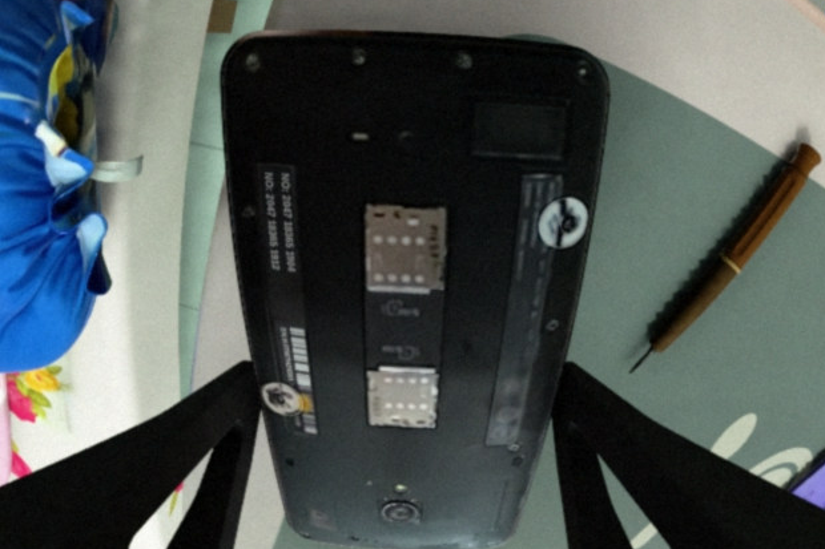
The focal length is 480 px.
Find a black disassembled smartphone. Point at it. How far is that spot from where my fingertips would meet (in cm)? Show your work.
Where the fingertips would meet: pixel (405, 384), depth ≈ 10.9 cm
Black disassembled smartphone: pixel (358, 285), depth ≈ 9.0 cm
Forward = object depth - fingertip depth = 9.0 - 10.9 = -1.9 cm
Right of the fingertips ≈ -0.8 cm
Down from the fingertips ≈ -2.6 cm
Total distance = sqrt(forward^2 + right^2 + down^2) = sqrt((-1.9)^2 + (-0.8)^2 + (-2.6)^2) = 3.3 cm
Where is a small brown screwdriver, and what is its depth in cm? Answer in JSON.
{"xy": [728, 259], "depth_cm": 13.0}
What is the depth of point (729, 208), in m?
0.131
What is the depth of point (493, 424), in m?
0.104
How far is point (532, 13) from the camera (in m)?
0.114
